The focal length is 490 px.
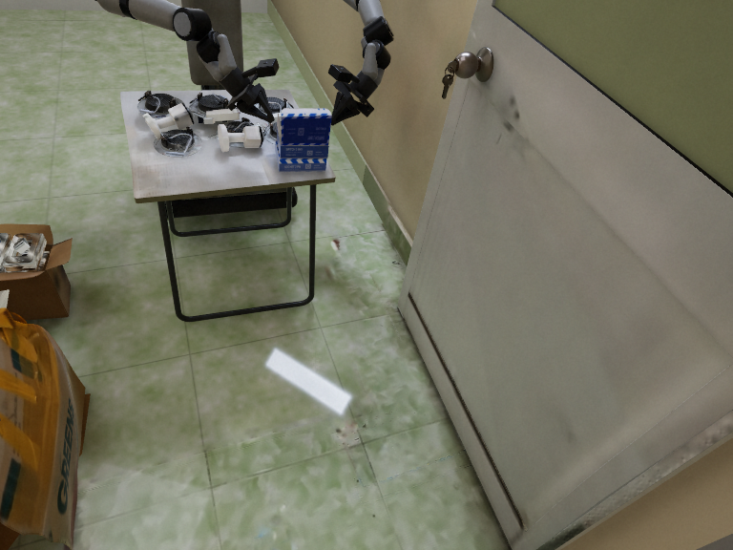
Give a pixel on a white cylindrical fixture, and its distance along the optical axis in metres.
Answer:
(177,113), 1.230 metres

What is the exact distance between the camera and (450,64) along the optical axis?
0.964 m

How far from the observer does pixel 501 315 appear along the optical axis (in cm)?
107.7

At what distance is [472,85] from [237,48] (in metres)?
0.867

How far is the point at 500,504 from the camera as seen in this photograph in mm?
1212

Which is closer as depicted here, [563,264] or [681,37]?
[681,37]

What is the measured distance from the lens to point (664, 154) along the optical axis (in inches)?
25.71

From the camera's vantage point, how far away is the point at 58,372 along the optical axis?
1091mm

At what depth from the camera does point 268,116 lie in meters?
1.182

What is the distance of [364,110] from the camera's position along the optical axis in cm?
122.3

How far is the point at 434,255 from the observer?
4.422 ft

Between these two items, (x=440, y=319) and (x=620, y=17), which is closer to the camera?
(x=620, y=17)

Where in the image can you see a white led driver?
(215, 116)

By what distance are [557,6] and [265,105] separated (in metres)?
0.653

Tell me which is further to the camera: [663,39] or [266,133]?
[266,133]

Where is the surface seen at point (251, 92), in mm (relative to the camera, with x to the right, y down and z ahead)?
(-260, -413, 1110)

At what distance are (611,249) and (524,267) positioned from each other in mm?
223

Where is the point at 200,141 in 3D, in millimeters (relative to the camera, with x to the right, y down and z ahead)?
(-429, -345, 1275)

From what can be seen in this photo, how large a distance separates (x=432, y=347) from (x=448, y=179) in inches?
20.08
